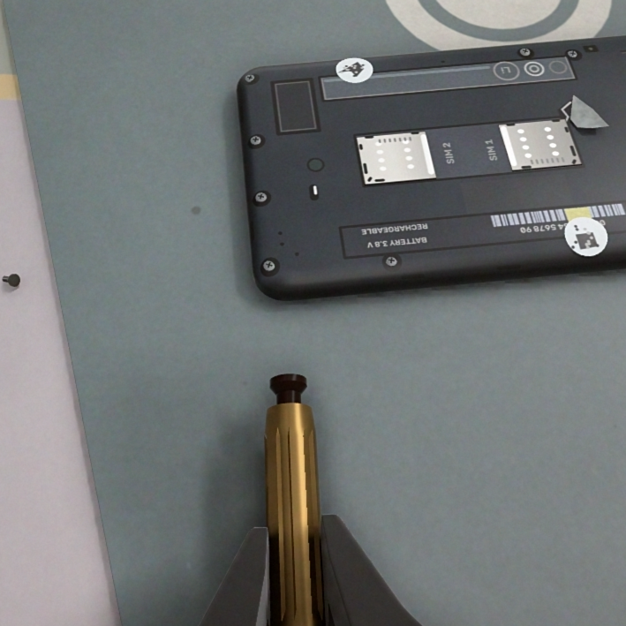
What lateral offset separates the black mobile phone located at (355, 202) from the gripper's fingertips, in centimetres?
right: 1.7 cm
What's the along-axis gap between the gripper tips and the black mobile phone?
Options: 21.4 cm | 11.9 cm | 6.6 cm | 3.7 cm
6.6 cm
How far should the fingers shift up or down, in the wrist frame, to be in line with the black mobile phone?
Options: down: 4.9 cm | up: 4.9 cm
up: 4.9 cm
